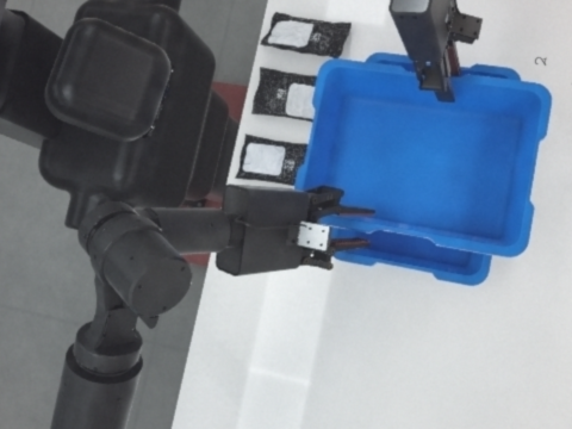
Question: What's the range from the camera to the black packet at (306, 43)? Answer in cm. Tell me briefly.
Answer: 104.5 cm.

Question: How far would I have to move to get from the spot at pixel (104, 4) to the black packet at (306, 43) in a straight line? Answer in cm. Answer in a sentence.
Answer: The distance is about 34.6 cm.

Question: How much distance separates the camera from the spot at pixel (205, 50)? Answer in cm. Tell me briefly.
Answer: Depth: 118.6 cm.

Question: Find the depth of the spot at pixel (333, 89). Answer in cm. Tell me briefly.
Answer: Estimated at 91.1 cm.

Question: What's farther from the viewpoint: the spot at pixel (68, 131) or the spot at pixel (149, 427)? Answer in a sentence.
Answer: That's the spot at pixel (149, 427).

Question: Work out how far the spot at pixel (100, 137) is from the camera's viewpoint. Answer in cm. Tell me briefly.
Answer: Around 105.3 cm.

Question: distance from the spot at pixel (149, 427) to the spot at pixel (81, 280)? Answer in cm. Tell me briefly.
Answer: Approximately 42.0 cm.

